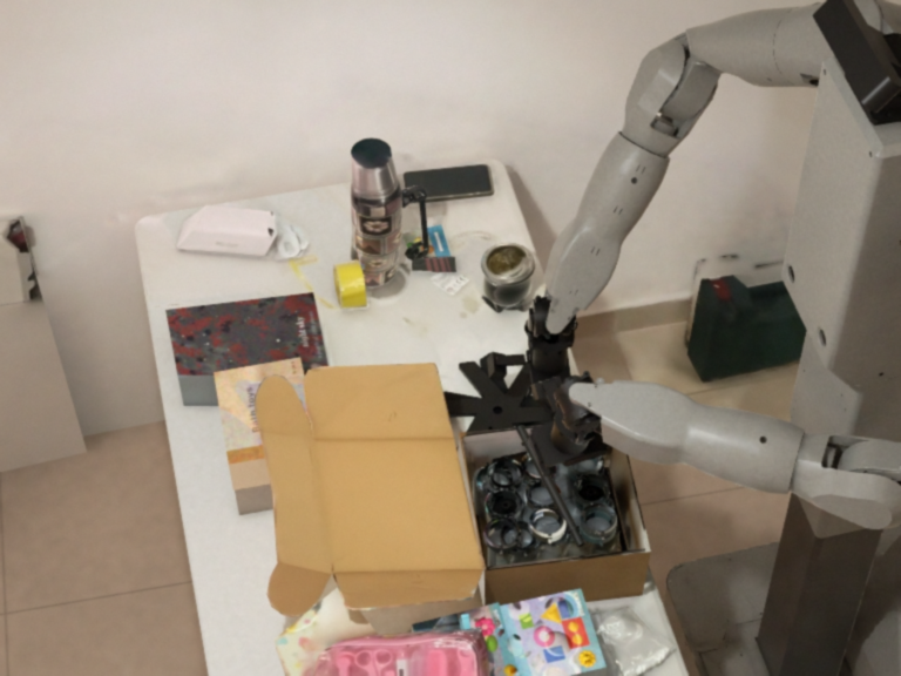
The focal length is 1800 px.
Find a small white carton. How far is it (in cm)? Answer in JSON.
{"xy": [216, 225], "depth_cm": 337.1}
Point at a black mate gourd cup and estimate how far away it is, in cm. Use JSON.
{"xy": [512, 274], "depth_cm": 323.6}
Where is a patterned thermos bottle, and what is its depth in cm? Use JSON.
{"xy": [372, 223], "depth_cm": 317.1}
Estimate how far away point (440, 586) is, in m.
2.734
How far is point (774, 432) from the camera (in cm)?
248.9
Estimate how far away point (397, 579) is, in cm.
275.0
